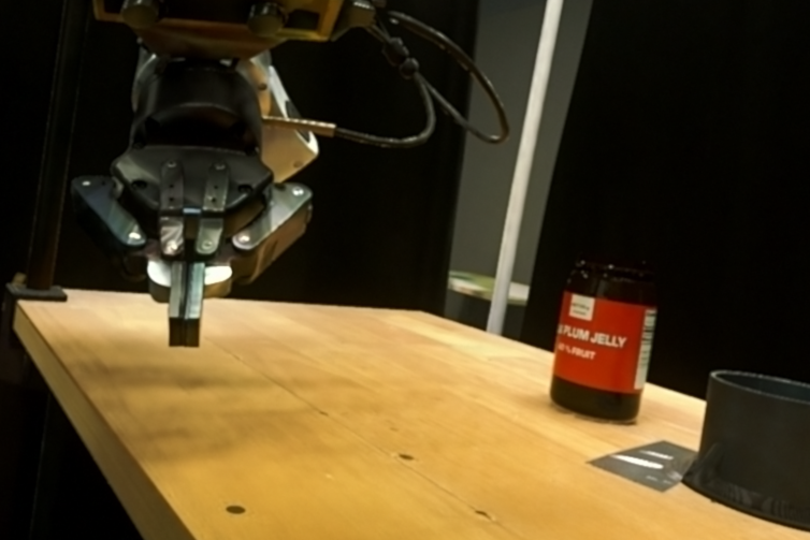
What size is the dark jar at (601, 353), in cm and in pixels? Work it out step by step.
True size ≈ 12.8 cm
Endpoints: (591, 417), (617, 257)
Size in pixels = √((617 - 591)² + (417 - 257)²) = 162 px
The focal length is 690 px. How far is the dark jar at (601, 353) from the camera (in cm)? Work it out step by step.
Distance from the camera = focal length × true size / size in pixels = 690 × 12.8 / 162 = 54.5 cm
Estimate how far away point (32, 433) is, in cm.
83.6
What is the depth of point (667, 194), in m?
1.03
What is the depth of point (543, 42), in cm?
132.9
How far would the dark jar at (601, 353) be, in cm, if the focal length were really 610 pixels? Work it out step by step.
Distance from the camera = focal length × true size / size in pixels = 610 × 12.8 / 162 = 48.2 cm
